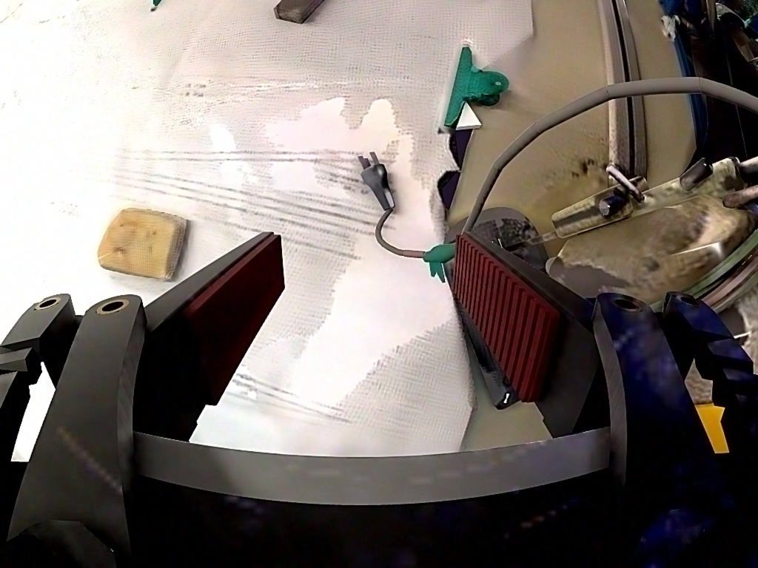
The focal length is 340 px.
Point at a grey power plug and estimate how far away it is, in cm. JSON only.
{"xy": [380, 181], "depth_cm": 33.4}
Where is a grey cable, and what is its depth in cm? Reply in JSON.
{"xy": [581, 105], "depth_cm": 9.8}
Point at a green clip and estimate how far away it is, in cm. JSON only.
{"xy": [476, 88], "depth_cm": 34.7}
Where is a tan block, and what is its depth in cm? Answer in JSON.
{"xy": [137, 233], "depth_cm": 32.6}
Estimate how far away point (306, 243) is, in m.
0.351
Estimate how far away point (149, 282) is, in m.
0.342
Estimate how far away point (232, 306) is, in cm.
7.3
